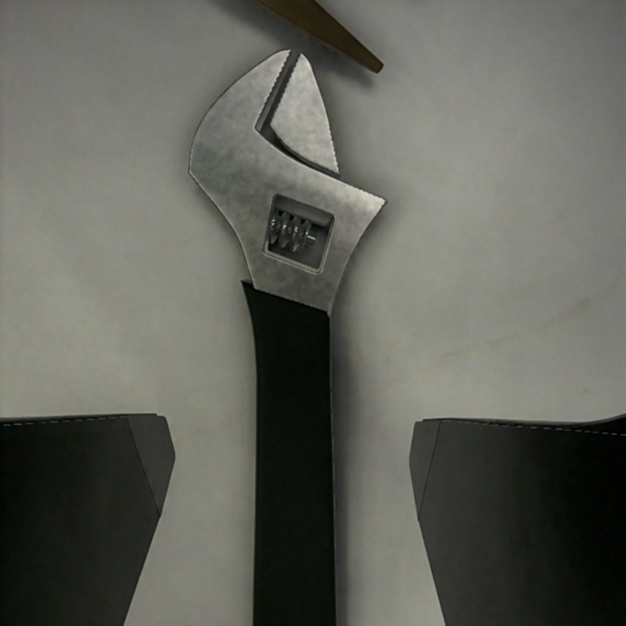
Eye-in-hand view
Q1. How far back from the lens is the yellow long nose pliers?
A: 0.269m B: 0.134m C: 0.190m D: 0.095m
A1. B: 0.134m

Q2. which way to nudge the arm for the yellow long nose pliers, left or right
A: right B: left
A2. A: right

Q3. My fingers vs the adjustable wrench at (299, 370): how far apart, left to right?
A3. right by 0.002m

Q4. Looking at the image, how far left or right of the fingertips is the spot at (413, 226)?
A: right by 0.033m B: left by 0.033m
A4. A: right by 0.033m

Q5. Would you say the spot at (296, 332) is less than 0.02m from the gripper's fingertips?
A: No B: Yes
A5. A: No

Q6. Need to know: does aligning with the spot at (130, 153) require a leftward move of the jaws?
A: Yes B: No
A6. A: Yes

